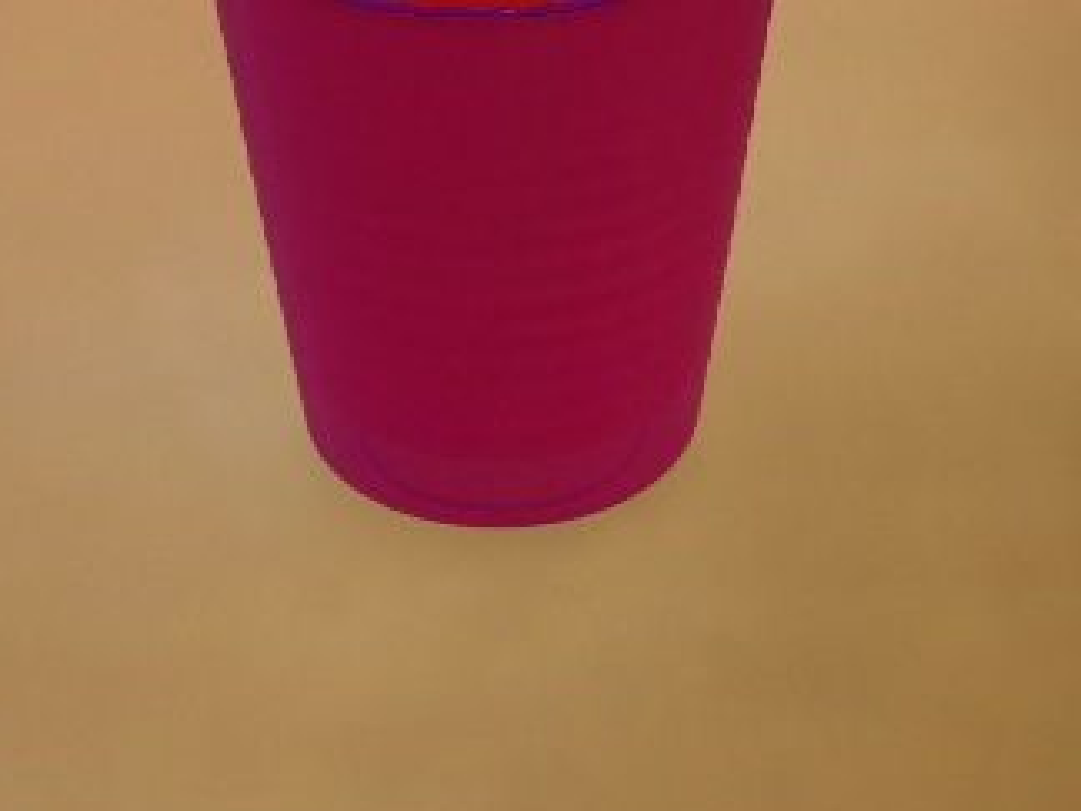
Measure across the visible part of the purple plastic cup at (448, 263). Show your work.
Physical span ≈ 5.8 cm
Opposite edges: (271, 263), (726, 263)
Apparent span = 726 − 271 = 455 px
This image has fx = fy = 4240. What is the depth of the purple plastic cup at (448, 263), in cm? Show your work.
Depth = focal length × physical span ÷ apparent span = 4240 × 5.8 ÷ 455 = 54.0 cm
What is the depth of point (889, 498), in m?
0.551
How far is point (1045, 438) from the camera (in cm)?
56.1
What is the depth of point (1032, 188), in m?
0.614
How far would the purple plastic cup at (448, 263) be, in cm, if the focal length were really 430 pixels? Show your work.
Depth = focal length × physical span ÷ apparent span = 430 × 5.8 ÷ 455 = 5.5 cm
